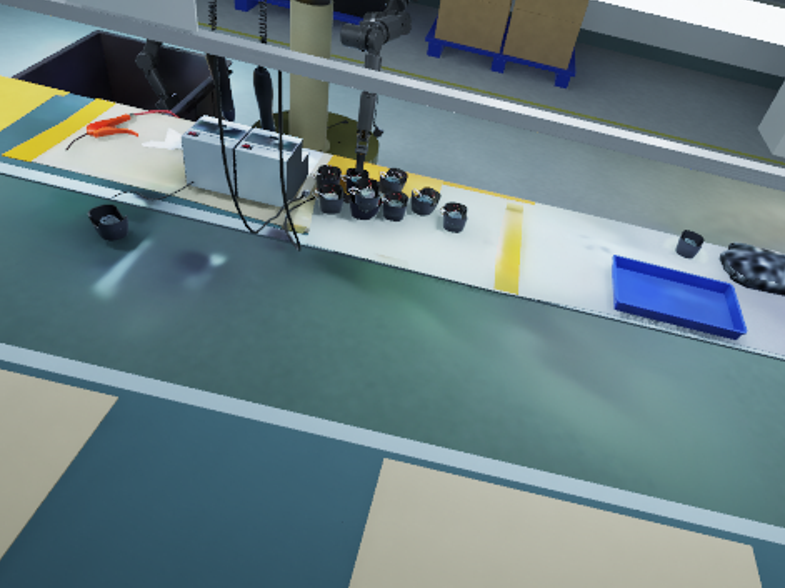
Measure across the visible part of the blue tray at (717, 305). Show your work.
Physical span ≈ 35.5 cm
Opposite edges: (612, 281), (741, 313)
Span in pixels = sqrt((741 - 612)^2 + (313 - 281)^2) = 133 px
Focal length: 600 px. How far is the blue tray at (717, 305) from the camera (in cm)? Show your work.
Distance = focal length * physical span / span in pixels = 600 * 35.5 / 133 = 160.2 cm
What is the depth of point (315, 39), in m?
2.259
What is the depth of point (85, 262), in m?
1.360
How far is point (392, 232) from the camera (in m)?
1.632
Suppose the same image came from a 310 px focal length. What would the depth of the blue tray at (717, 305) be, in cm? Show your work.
Distance = focal length * physical span / span in pixels = 310 * 35.5 / 133 = 82.7 cm
